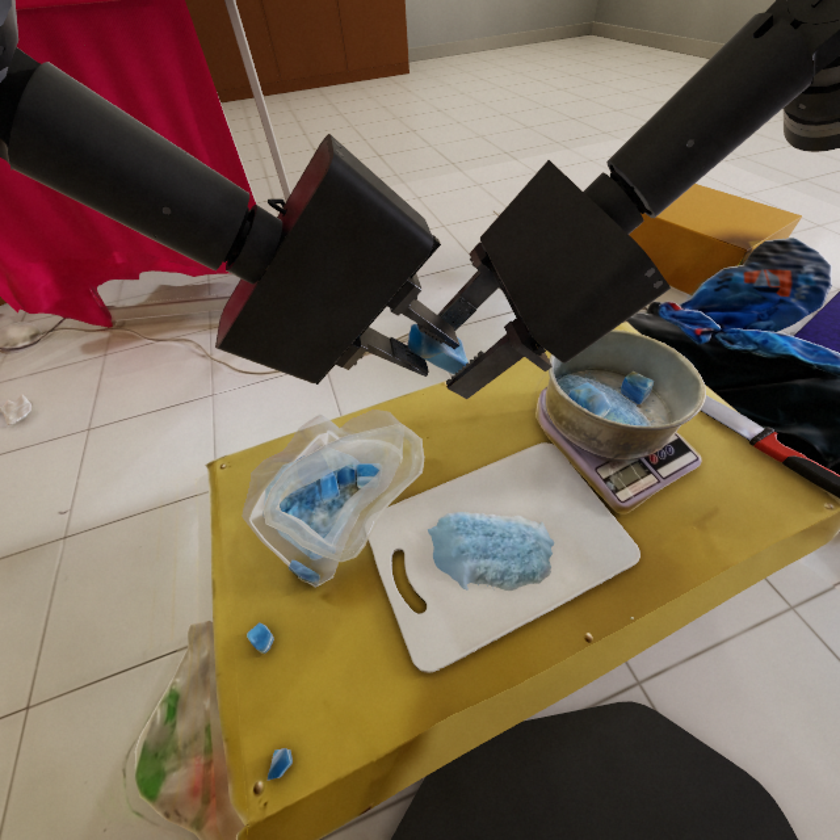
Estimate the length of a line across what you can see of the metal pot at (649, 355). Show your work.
Real span ≈ 20.1 cm
Edge pixels: (553, 423), (694, 367)
Span in the image = √((694 − 553)² + (423 − 367)²) = 152 px
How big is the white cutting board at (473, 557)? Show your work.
Real span ≈ 30.1 cm
Edge pixels: (389, 600), (597, 496)
Span in the image = √((597 − 389)² + (600 − 496)²) = 233 px
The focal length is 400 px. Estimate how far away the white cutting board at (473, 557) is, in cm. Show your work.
Depth = focal length × real span ÷ span in the image = 400 × 30.1 ÷ 233 = 51.7 cm
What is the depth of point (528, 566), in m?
0.47
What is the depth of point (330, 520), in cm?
53.4
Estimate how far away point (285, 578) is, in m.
0.50
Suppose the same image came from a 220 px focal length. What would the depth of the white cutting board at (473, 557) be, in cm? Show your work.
Depth = focal length × real span ÷ span in the image = 220 × 30.1 ÷ 233 = 28.4 cm
